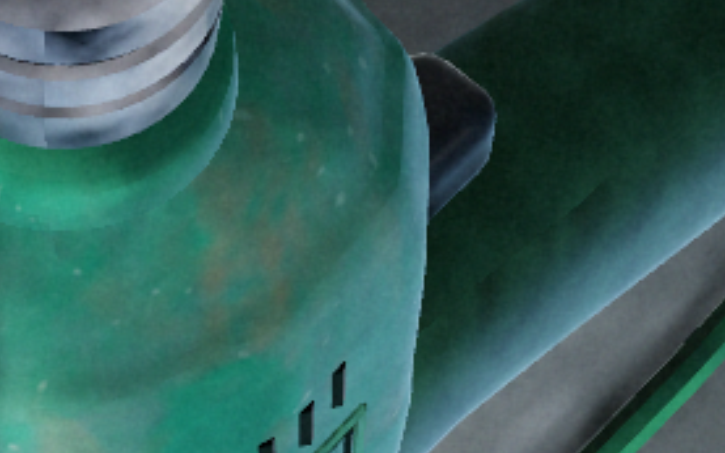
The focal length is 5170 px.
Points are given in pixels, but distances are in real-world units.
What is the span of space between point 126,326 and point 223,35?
31mm

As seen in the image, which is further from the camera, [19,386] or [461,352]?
[461,352]

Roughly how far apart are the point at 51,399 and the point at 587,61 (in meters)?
0.147

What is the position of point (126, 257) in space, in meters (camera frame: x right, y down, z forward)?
(-0.023, 0.003, 0.498)

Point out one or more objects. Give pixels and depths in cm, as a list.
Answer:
- green drill cord (671, 383): 84.4 cm
- green power drill (270, 305): 51.4 cm

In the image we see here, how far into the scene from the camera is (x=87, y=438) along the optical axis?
515mm

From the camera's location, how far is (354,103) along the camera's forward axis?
518 mm

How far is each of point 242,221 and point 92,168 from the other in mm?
23

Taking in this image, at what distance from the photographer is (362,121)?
0.519 m

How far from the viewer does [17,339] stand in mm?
504

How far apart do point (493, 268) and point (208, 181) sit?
117 millimetres

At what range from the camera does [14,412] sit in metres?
0.510

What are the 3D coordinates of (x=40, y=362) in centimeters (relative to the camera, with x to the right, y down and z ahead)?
(-3.2, 1.3, 50.7)

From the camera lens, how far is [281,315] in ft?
1.691

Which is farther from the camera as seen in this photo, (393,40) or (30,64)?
(393,40)

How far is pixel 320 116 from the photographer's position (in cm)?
51.1

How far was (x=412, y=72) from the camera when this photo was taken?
533mm

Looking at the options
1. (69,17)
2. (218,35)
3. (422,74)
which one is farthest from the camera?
(422,74)
